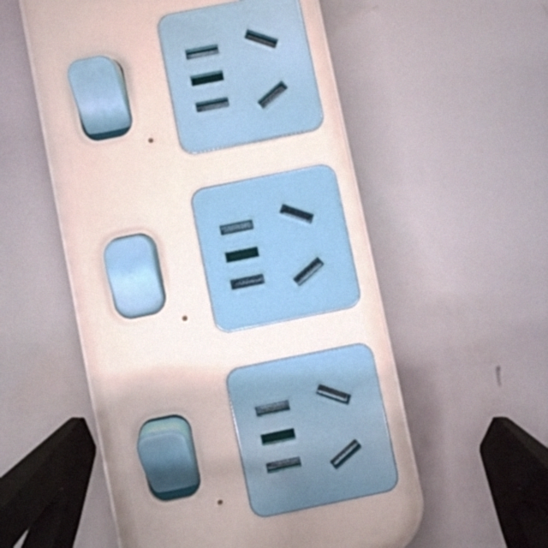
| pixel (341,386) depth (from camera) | 90 mm |
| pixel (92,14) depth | 94 mm |
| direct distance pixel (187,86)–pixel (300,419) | 80 mm |
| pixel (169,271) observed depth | 91 mm |
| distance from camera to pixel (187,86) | 93 mm |
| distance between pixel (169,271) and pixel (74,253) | 22 mm |
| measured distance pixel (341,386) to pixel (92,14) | 103 mm |
